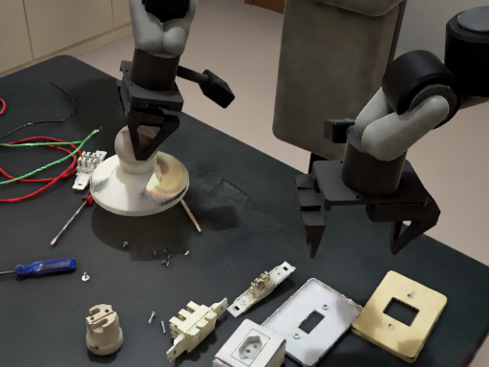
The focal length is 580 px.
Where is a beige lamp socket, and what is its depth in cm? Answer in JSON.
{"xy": [102, 324], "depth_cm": 65.1}
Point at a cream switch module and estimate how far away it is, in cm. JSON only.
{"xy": [190, 328], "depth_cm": 65.9}
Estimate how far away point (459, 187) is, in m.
2.192
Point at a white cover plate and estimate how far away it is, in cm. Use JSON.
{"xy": [300, 341], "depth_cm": 69.1}
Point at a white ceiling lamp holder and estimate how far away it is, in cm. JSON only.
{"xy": [160, 194], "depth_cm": 78.9}
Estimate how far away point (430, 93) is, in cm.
49.0
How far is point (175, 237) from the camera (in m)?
0.827
